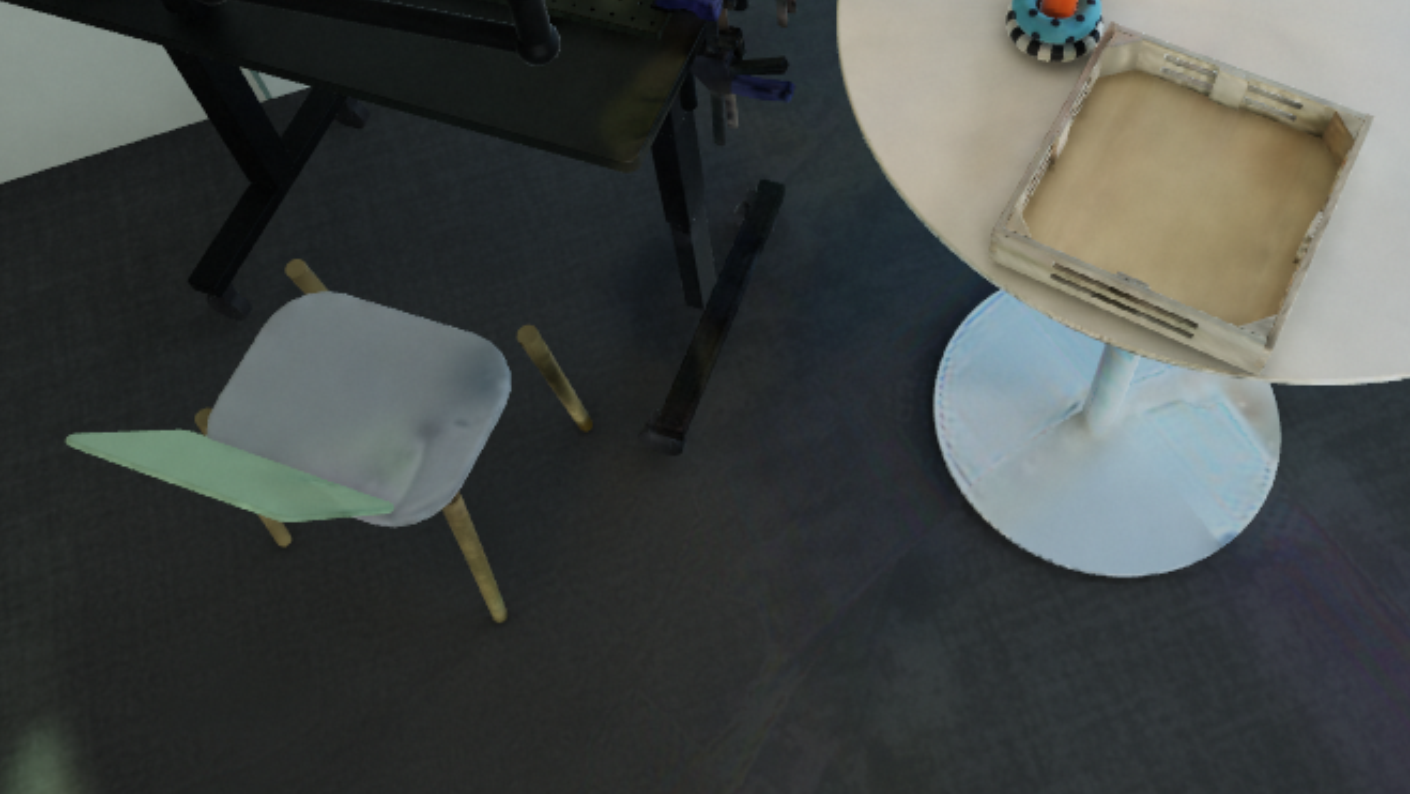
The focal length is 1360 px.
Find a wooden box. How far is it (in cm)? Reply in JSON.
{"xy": [1239, 219], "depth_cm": 138.4}
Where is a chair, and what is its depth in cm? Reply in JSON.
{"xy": [399, 444], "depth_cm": 201.3}
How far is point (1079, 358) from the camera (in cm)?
247.4
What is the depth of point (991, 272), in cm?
138.0
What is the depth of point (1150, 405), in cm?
241.6
